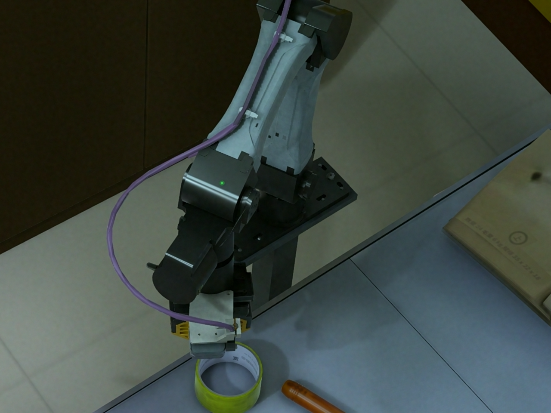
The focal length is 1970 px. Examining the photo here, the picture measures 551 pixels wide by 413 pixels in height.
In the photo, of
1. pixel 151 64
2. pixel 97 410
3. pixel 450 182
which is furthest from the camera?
pixel 450 182

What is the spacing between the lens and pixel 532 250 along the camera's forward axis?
2.617 metres

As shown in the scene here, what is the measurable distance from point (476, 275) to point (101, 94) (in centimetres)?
93.3

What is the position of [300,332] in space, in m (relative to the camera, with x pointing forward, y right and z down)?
(2.587, 0.033, 0.166)

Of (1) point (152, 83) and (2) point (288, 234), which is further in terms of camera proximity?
(1) point (152, 83)

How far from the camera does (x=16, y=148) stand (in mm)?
3304

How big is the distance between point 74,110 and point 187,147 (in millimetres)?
400

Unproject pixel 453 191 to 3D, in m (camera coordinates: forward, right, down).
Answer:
(2.739, 0.249, -0.021)

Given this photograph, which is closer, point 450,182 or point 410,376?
point 410,376

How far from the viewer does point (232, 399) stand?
2473 mm

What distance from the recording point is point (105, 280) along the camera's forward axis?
354.7 centimetres

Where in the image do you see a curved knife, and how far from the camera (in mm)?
(287,388), 2512 mm

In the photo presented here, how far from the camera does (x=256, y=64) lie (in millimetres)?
2285

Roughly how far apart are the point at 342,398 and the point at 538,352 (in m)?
0.273

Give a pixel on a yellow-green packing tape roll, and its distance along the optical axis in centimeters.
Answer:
(245, 353), 252.5 centimeters

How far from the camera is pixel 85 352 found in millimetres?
3458

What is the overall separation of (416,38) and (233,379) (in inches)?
60.27

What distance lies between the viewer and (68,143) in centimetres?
339.0

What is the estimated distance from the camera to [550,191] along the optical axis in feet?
8.768
